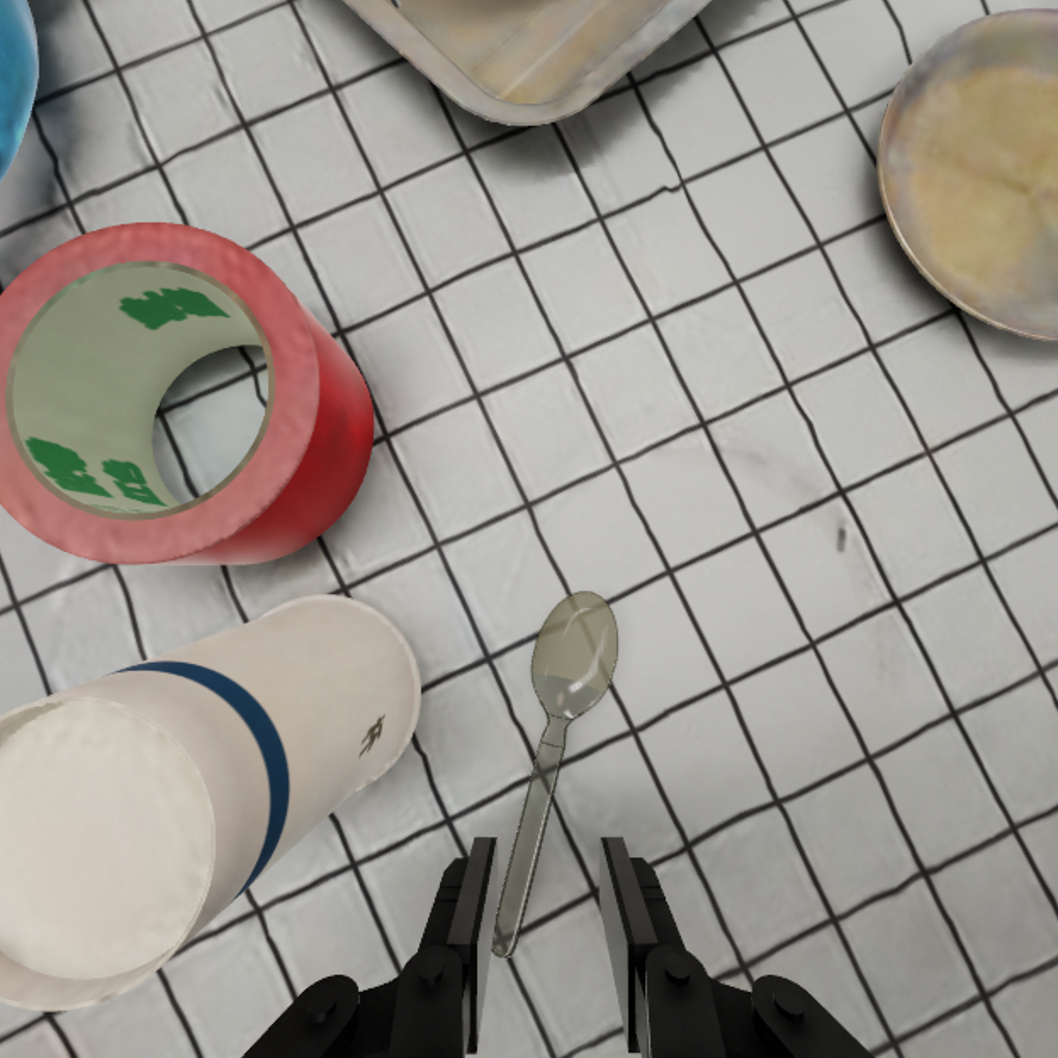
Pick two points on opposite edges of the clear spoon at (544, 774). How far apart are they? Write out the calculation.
Real size ~ 13.2 cm
Edge pixels: (499, 957), (591, 591)
Apparent size = sqrt((591 - 499)**2 + (957 - 591)**2) = 377 px
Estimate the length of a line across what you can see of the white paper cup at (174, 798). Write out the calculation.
Real size ~ 4.9 cm
Edge pixels: (76, 686), (250, 886)
Apparent size = sqrt((250 - 76)**2 + (886 - 686)**2) = 265 px
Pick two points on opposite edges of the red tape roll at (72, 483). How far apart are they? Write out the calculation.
Real size ~ 9.9 cm
Edge pixels: (168, 222), (168, 565)
Apparent size = 565 - 222 = 343 px
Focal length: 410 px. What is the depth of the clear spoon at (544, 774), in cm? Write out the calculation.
Distance from the camera = focal length * real size / apparent size = 410 * 13.2 / 377 = 14.4 cm
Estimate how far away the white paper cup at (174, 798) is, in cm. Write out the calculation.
Distance from the camera = focal length * real size / apparent size = 410 * 4.9 / 265 = 7.6 cm
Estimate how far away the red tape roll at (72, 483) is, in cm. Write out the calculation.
Distance from the camera = focal length * real size / apparent size = 410 * 9.9 / 343 = 11.8 cm
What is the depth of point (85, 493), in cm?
12.1
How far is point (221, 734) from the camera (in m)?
0.08
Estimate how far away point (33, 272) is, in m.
0.12
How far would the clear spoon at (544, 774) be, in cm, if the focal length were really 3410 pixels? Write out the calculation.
Distance from the camera = focal length * real size / apparent size = 3410 * 13.2 / 377 = 119.4 cm
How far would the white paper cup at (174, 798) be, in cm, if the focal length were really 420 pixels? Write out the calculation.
Distance from the camera = focal length * real size / apparent size = 420 * 4.9 / 265 = 7.8 cm
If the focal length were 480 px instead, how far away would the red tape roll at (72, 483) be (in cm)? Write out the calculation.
Distance from the camera = focal length * real size / apparent size = 480 * 9.9 / 343 = 13.9 cm
